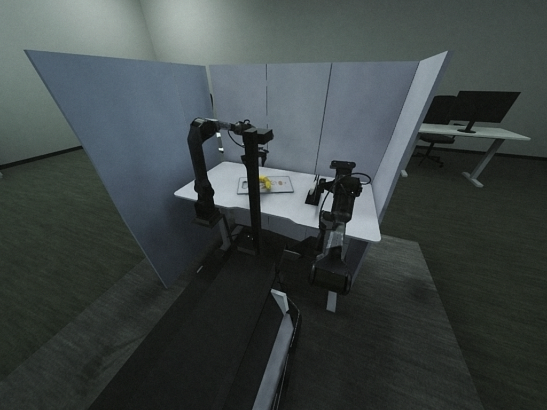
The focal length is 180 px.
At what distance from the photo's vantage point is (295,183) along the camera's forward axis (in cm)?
124.5

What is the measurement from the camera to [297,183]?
1.239 meters

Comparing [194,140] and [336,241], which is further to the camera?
[194,140]

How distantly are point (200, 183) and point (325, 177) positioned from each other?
890 millimetres

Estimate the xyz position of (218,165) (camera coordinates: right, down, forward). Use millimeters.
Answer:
(-457, -328, 1490)

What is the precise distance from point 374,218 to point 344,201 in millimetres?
590

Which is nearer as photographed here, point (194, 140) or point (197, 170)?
point (194, 140)

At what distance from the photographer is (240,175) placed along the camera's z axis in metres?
1.337

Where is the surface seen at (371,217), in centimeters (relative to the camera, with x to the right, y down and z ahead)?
(51.9, 6.4, 94.5)

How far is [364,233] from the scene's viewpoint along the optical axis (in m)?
0.844

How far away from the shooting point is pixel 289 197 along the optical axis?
1099mm

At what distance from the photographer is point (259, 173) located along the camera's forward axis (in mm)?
1369

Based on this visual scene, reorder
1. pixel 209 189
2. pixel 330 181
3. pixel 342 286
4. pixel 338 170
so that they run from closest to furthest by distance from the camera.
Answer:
pixel 342 286
pixel 338 170
pixel 330 181
pixel 209 189

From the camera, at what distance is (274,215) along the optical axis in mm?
959

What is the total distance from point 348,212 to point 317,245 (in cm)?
32.0

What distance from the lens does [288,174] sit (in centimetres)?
136.3

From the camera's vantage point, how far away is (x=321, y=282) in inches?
16.83

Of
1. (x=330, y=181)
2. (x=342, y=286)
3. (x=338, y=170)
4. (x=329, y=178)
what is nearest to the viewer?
(x=342, y=286)

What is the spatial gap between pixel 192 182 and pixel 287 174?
0.684m

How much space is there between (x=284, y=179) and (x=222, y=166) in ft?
1.850

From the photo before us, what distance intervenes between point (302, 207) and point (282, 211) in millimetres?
118

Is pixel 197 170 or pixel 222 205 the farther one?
pixel 222 205

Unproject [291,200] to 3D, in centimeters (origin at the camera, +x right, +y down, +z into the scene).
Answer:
(10.7, -2.4, 106.6)
